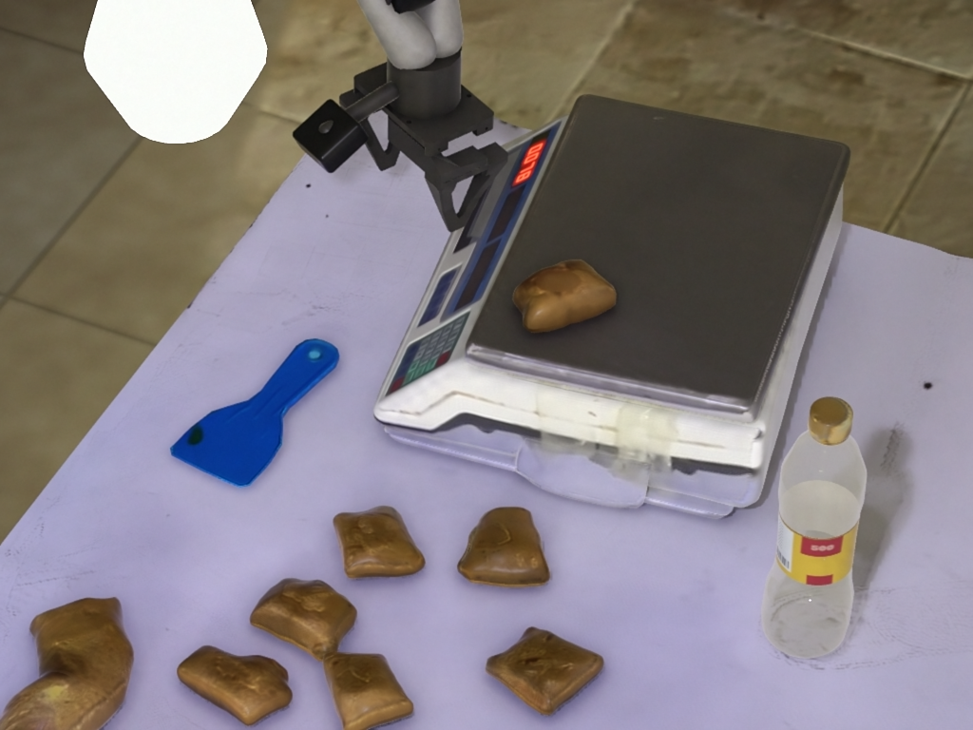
measured depth of the brown dough portion near (557, 306): 9.5 ft
distance camera to the clear bottle near (810, 506): 8.9 ft
the brown dough portion near (557, 306) longest dimension: 0.2 ft
the clear bottle near (810, 506) measured width: 0.2 ft
